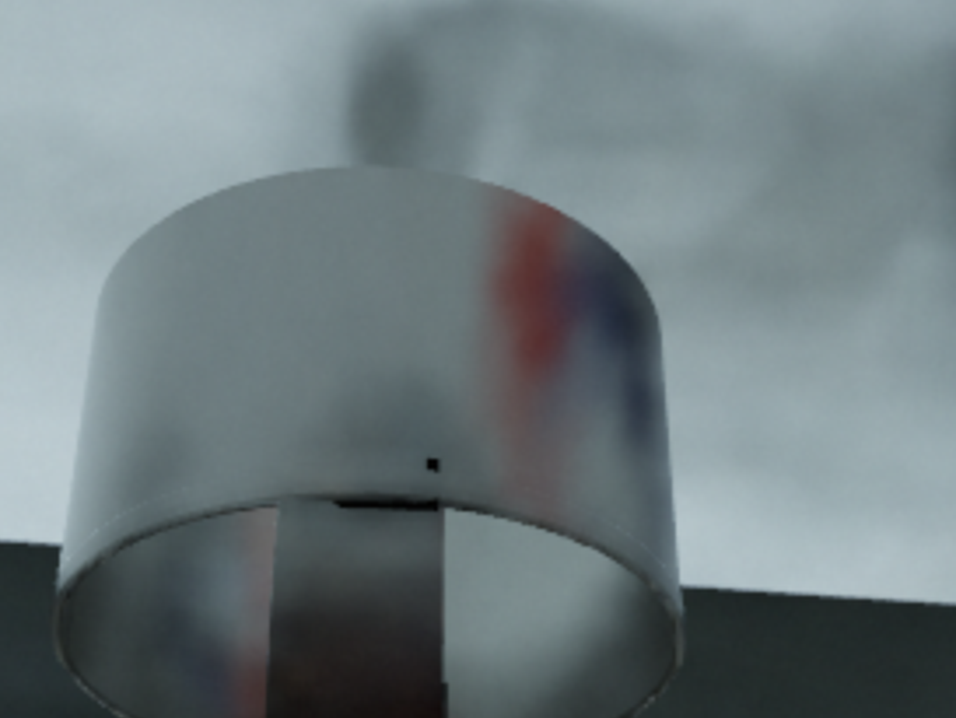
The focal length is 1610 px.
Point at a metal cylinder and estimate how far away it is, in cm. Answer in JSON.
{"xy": [320, 600], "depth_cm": 11.7}
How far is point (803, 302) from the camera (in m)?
0.229
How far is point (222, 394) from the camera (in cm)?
12.8
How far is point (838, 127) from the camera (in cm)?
20.0
